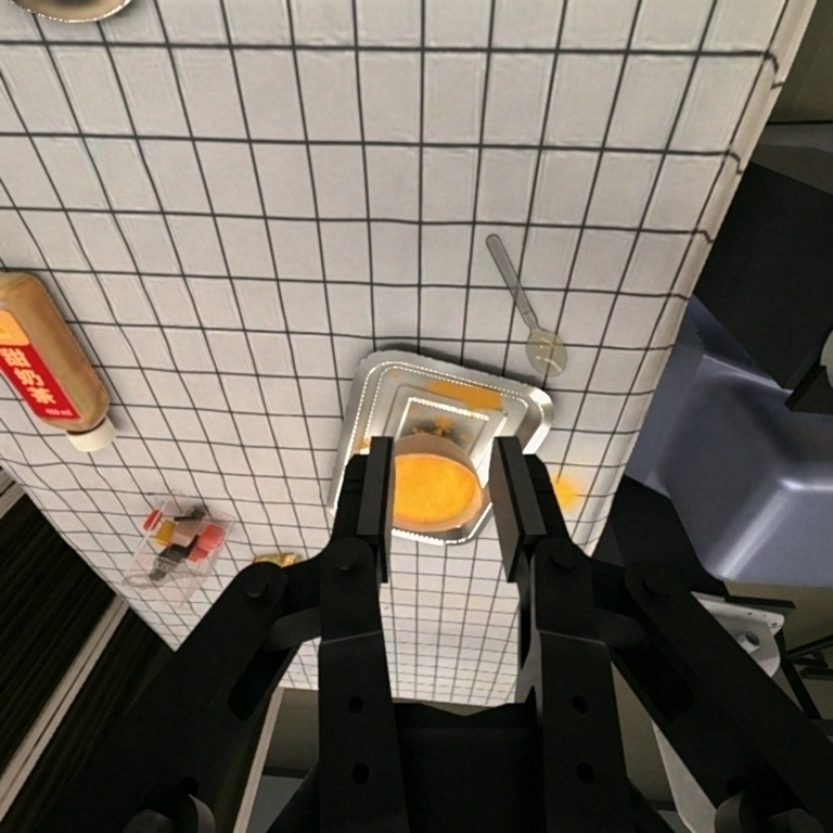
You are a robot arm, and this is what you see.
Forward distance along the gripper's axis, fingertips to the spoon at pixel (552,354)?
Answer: Around 22.9 centimeters.
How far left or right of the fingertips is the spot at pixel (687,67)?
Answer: Right: 14.5 centimeters.
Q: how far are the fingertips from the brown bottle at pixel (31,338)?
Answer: Around 40.2 centimeters.
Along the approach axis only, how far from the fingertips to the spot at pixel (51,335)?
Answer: Around 23.9 centimeters.
